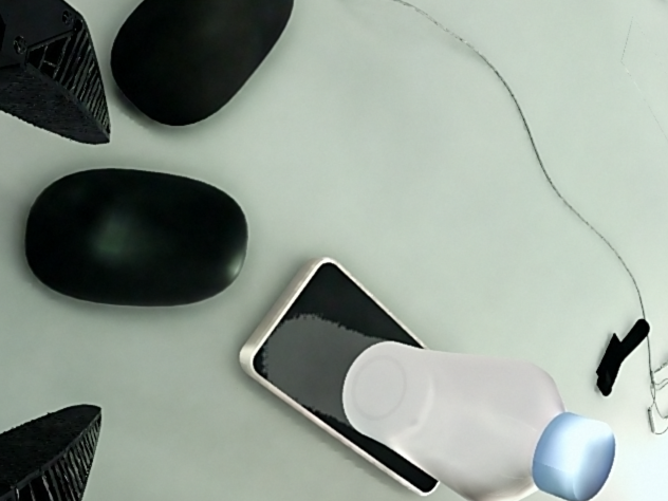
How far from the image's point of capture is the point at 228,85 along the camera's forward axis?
251 millimetres

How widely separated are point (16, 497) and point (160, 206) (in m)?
0.14

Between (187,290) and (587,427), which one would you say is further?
(187,290)

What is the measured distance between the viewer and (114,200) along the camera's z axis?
21.1cm

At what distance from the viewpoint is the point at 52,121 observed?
14.4cm

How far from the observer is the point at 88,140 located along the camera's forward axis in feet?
0.55

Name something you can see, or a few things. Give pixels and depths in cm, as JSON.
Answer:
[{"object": "water bottle", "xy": [456, 429], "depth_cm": 19.1}, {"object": "black mouse", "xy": [97, 244], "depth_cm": 20.7}]

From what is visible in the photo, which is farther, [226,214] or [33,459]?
[226,214]

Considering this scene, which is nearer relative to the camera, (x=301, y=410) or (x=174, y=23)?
(x=174, y=23)

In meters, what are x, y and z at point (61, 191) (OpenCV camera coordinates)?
(-0.119, -0.028, 0.209)

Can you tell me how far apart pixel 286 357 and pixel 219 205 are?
3.41 inches

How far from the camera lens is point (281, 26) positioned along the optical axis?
0.873ft

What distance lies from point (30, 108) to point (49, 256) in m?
0.09

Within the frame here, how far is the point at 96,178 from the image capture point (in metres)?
0.21

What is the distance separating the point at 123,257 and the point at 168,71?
91 mm

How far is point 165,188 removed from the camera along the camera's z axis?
0.22m

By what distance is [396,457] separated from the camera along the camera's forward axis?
0.983ft

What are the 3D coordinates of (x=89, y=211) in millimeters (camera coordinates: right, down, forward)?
(-104, -18, 207)
